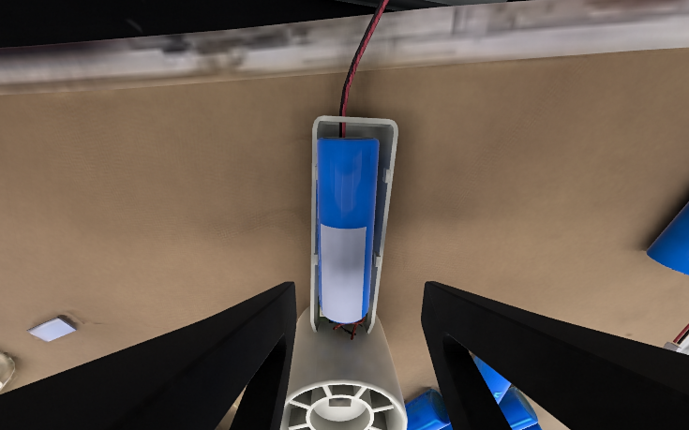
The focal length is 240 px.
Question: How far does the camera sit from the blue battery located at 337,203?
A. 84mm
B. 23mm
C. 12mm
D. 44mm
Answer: A

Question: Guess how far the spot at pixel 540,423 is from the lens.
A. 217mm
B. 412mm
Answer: A

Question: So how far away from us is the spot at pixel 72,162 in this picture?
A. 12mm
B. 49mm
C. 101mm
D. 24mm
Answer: C

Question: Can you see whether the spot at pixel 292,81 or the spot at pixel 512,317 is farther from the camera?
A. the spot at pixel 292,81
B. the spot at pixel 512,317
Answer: A

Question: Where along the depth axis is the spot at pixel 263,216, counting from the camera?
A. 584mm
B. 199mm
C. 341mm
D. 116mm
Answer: D

